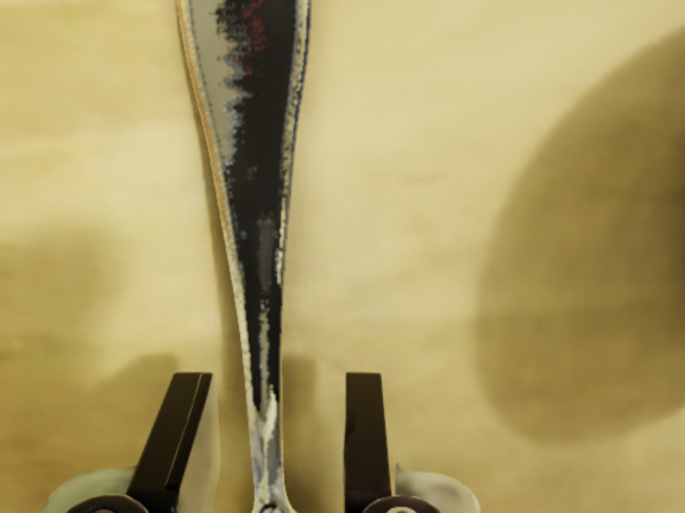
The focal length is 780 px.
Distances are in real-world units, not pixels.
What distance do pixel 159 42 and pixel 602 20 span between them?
7.6cm

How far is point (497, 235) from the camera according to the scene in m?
0.153

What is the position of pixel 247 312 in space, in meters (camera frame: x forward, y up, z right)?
(0.147, -0.011, -0.018)

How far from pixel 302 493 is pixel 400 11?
11.3 cm

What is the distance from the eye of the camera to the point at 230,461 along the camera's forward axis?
18.0cm

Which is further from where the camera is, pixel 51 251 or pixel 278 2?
pixel 51 251

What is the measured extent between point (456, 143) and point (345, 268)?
1.31 inches

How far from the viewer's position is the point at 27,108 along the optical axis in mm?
139

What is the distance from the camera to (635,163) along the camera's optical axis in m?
0.146

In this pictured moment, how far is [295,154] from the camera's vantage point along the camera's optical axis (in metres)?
0.144

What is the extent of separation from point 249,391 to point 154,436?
1.40 inches

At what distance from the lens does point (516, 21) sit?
133 millimetres

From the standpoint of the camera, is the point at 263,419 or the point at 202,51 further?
the point at 263,419

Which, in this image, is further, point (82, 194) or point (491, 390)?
point (491, 390)

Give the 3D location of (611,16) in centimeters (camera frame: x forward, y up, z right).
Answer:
(13.3, 4.1, 4.6)

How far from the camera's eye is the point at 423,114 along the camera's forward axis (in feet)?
0.461

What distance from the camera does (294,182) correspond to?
147 millimetres
